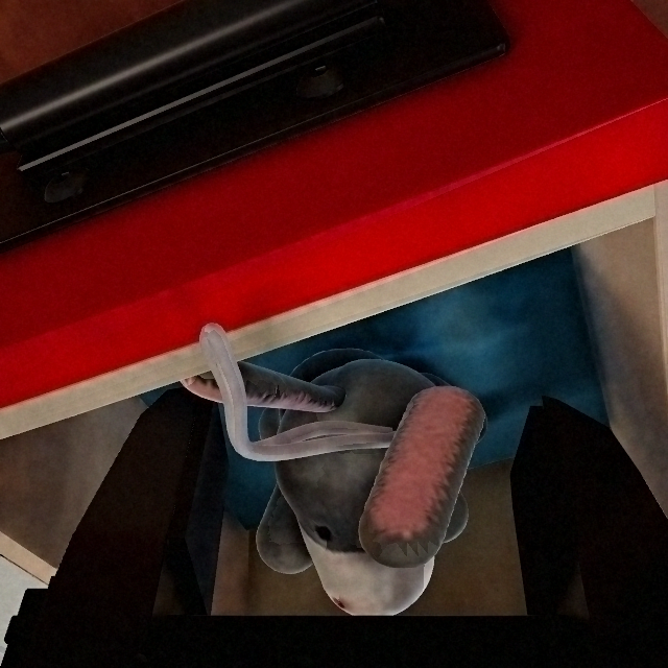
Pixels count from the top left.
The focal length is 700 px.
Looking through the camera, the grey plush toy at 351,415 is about 10.9 centimetres away.
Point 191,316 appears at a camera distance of 8.3 centimetres.
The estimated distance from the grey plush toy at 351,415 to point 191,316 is 3.6 centimetres.
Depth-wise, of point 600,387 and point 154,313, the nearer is point 154,313.
